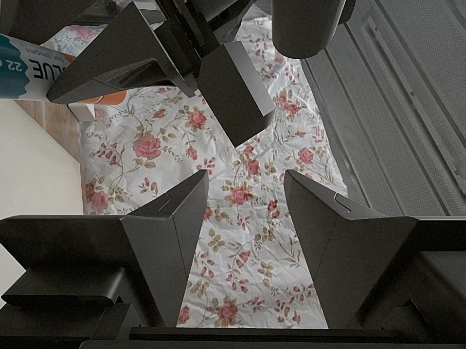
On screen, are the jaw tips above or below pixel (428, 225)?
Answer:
Above.
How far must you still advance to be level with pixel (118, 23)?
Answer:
0.005 m.
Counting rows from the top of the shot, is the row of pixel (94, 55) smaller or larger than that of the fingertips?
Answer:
Smaller.
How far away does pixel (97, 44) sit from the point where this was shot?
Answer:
0.087 m.
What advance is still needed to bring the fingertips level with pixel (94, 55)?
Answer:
0.008 m.
